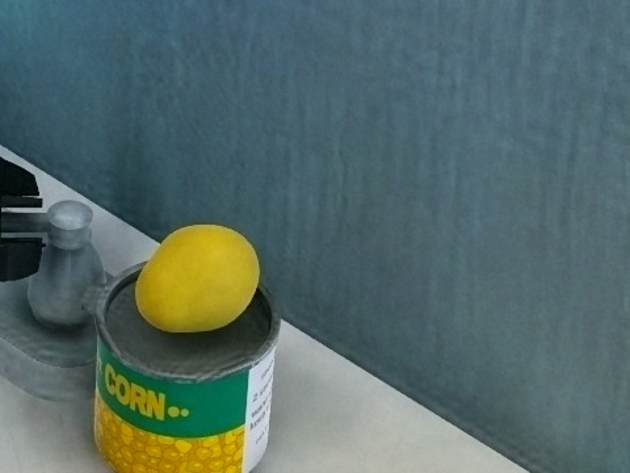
Question: What's the 3D distance point x=607, y=280 to the yellow lemon at x=213, y=292 in inches? Tell me briefly.
Answer: Approximately 5.3 inches.

Question: Give me the range from the camera to point x=33, y=405. Report lengths in inches. Answer in a sentence.
Answer: I'd say 48.6 inches.

Question: How far away does point x=391, y=12 sit from the point where this was shot in inches? Tell me briefly.
Answer: About 45.8 inches.

Question: Distance of point x=33, y=405 relative to point x=368, y=49 in inches? Answer in a sentence.
Answer: I get 7.2 inches.

Question: How far away from the viewer does point x=127, y=59 sit in inches? Tell me briefly.
Answer: About 50.2 inches.

Question: Estimate the distance between the camera and point x=444, y=241. Report lengths in inches. Tell me briefly.
Answer: About 47.3 inches.

Question: Report the depth value at point x=607, y=280. Report lengths in inches. Tell me briefly.
Answer: Approximately 45.4 inches.

